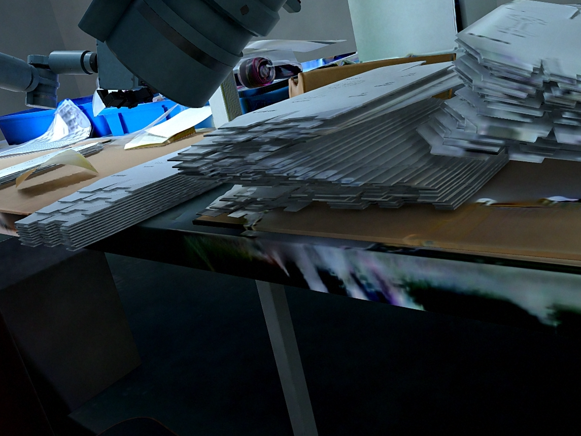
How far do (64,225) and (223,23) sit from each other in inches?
10.20

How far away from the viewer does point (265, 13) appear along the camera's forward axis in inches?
11.60

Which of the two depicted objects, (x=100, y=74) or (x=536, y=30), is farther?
(x=100, y=74)

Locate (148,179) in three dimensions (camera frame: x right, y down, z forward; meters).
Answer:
(-0.144, -0.039, 0.542)

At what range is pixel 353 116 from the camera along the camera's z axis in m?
0.36

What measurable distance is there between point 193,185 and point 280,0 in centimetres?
29.2

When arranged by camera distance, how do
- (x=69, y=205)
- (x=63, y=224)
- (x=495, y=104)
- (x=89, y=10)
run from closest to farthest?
(x=89, y=10) → (x=495, y=104) → (x=63, y=224) → (x=69, y=205)

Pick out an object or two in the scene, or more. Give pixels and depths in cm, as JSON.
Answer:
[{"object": "white label sheet", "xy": [63, 134], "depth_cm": 145.1}]

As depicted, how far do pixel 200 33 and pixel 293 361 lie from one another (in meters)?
0.93

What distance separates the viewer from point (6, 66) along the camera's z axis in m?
1.01

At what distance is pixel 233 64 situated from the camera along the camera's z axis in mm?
321

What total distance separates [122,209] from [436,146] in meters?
0.29

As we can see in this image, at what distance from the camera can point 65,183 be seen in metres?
0.79

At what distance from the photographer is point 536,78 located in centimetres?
33.1

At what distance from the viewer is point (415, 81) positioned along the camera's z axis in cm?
41.9

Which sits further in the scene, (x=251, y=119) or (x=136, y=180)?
(x=136, y=180)

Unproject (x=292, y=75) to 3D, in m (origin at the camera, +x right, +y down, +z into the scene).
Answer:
(0.003, -0.300, 1.129)

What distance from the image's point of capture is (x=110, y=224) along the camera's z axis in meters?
0.49
